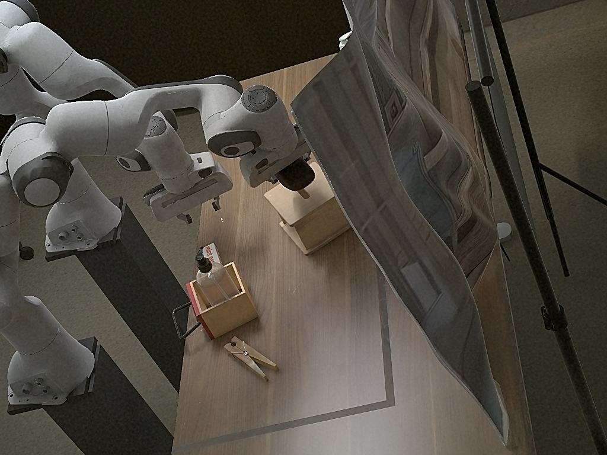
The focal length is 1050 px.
### Depth reading at the red fronted drawer near <226, 313> in meters? Roughly is fine.
2.4 m, roughly.

### For this image, determine the depth of the point at <156, 242>. Report lengths in meters. Roughly is fine.
That's 4.1 m.

### Please report the distance between the lens and the point at <278, 380>. Report lengths in meters. Roughly is fine.
Around 2.2 m.

### is the point at <258, 109> more distant from the lens than the point at <26, 410>
Answer yes or no.
No.

### Find the depth of the point at <539, 327>. Report lengths in meters. Roughly is fine.
Depth: 3.2 m.

### Find the depth of the point at <12, 231>. Report lengths in meters. Roughly is fine.
Maybe 2.1 m.

